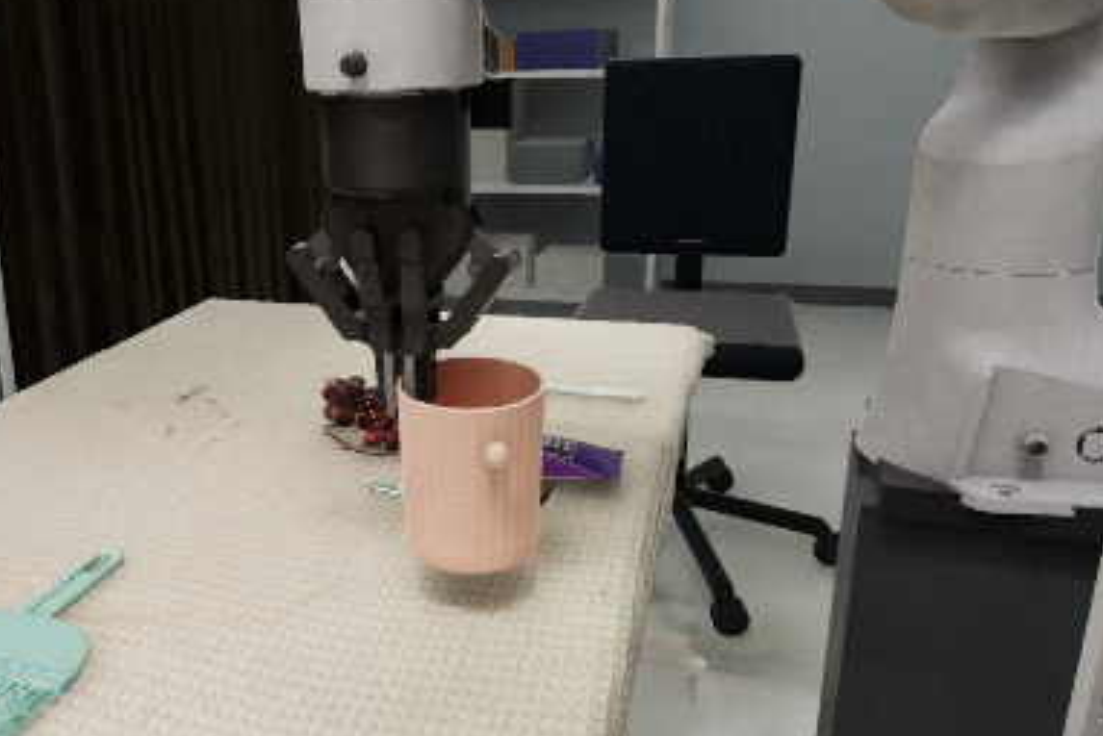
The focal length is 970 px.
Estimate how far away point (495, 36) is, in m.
0.520
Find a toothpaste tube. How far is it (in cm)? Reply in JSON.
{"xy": [558, 454], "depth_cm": 67.9}
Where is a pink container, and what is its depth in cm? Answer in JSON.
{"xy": [446, 454], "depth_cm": 49.3}
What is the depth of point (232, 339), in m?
1.067
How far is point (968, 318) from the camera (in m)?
0.608
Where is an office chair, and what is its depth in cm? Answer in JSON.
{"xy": [700, 145], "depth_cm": 215.9}
